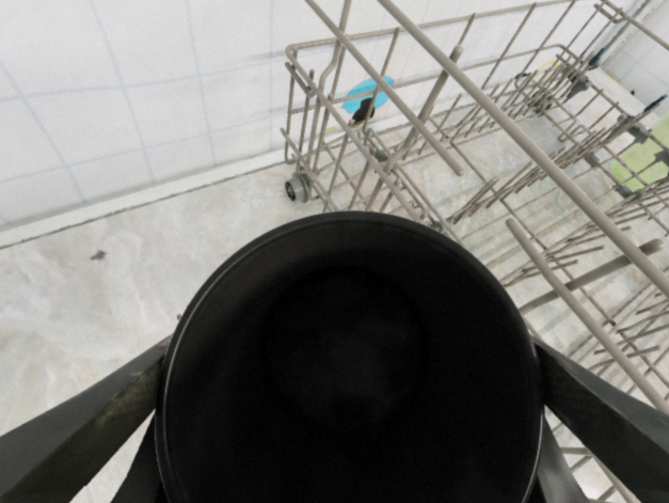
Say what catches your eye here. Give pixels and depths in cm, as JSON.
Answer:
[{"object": "grey wire dish rack", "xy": [577, 77], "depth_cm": 51.3}]

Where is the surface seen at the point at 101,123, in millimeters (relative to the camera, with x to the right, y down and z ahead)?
(-220, -121, 321)

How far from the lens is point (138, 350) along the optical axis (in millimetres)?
302

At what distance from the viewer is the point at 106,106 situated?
0.311 metres

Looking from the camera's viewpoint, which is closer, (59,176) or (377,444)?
(377,444)

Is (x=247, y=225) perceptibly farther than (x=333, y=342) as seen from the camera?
Yes

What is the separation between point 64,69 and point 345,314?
30.3cm

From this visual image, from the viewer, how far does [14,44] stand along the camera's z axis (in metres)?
0.243

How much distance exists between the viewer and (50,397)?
0.274m

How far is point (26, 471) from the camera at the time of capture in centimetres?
4.4

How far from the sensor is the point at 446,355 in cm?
12.5

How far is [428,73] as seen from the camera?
1.704ft

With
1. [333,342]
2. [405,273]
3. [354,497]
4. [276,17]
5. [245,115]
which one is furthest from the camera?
[245,115]

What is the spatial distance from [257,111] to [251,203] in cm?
11.2

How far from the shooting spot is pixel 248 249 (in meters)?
0.074

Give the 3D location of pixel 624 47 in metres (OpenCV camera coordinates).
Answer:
(0.622, -0.437, 0.731)

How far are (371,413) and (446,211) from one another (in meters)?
0.347

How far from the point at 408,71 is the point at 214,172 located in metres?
0.309
